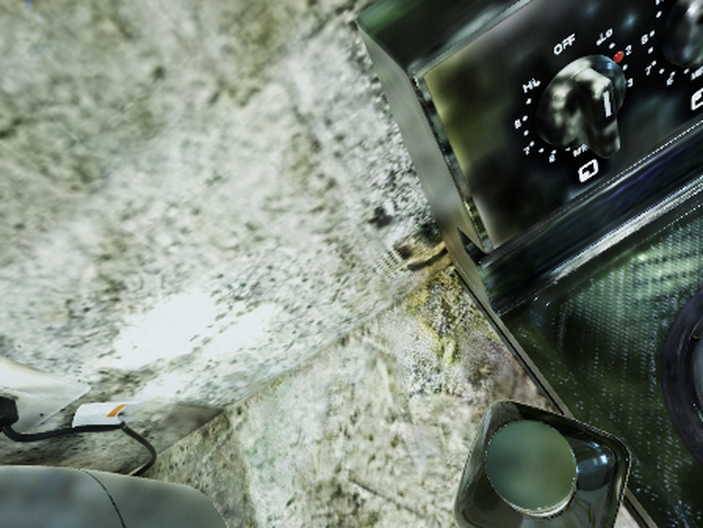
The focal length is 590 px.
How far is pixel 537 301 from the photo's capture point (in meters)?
0.49

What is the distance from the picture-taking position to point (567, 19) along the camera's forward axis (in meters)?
0.27

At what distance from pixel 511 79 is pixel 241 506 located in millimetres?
456

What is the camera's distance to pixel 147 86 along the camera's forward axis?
0.926 feet

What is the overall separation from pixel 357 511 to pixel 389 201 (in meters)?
0.28

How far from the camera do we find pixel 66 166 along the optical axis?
293mm

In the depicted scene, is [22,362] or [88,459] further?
[88,459]

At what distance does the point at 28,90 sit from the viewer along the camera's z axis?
0.26 metres

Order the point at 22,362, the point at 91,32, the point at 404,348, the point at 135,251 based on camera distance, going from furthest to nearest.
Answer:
the point at 404,348 > the point at 22,362 > the point at 135,251 > the point at 91,32

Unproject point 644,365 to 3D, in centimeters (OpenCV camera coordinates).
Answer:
(22.0, 7.7, 45.0)

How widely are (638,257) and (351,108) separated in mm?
277

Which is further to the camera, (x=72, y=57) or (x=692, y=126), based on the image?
(x=692, y=126)

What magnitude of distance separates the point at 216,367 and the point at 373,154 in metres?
0.25

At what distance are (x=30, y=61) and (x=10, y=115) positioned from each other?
1.12 inches

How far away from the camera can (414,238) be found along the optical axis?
0.52 meters

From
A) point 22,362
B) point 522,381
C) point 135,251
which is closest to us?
point 135,251

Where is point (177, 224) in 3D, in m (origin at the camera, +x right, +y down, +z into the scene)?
(-0.109, -0.024, 0.363)

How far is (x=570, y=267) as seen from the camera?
0.48 m

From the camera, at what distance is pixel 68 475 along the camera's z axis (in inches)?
15.95

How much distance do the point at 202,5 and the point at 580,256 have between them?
0.35 m

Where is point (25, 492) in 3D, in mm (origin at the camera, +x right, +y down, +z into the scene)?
(-206, 144, 360)

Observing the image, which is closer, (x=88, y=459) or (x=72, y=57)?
(x=72, y=57)

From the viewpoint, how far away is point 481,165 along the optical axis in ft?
1.02
